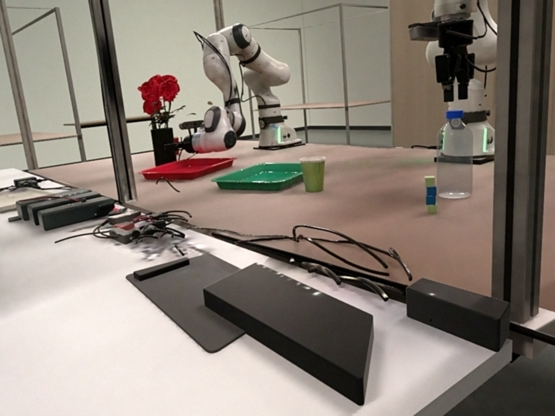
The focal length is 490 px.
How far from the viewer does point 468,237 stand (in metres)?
0.890

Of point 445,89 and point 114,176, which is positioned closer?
point 445,89

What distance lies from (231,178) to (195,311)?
3.090ft

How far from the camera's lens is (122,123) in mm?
1414

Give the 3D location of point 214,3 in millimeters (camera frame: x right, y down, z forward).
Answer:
(-377, -1223, 2944)

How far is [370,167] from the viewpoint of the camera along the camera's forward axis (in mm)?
1694

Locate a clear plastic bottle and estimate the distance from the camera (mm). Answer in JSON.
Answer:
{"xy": [447, 146], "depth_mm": 1140}

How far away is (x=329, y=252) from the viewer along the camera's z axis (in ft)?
2.550

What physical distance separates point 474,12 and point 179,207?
856mm

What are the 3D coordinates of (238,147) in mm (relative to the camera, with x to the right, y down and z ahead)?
(-211, -328, 2645)

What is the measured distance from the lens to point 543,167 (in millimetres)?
546

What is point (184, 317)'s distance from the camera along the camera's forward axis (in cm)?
67.2

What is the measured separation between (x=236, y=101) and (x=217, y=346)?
1555 millimetres

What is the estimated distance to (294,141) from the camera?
8.027 ft

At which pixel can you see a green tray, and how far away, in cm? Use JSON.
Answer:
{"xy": [285, 171], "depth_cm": 171.9}

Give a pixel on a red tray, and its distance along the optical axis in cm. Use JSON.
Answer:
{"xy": [206, 166], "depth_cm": 202.8}

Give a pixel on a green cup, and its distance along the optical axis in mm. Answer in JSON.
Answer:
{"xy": [315, 168], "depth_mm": 1343}

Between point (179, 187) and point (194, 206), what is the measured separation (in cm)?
30.8

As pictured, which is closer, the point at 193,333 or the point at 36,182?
the point at 193,333

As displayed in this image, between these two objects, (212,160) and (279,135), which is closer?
(212,160)

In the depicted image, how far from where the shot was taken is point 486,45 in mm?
1492
